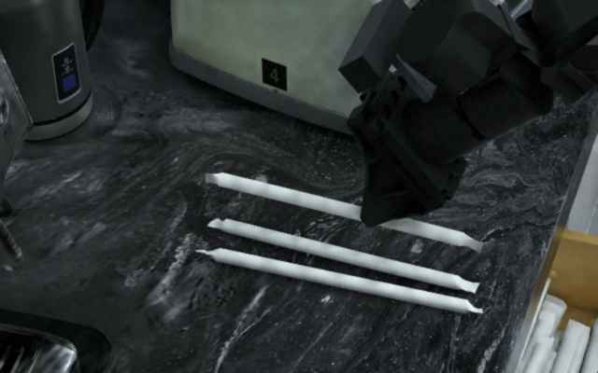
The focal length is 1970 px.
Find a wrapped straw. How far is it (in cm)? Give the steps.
Position in the image: (325, 207)
Opposite edges: (205, 175), (360, 213)
Size in the image = √((360 − 205)² + (213 − 175)²) = 160 px
True size ≈ 13.6 cm
Depth = focal length × true size / size in the image = 1970 × 13.6 / 160 = 167.4 cm
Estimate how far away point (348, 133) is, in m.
1.733
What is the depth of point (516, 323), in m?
1.561
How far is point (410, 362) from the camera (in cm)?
153.0
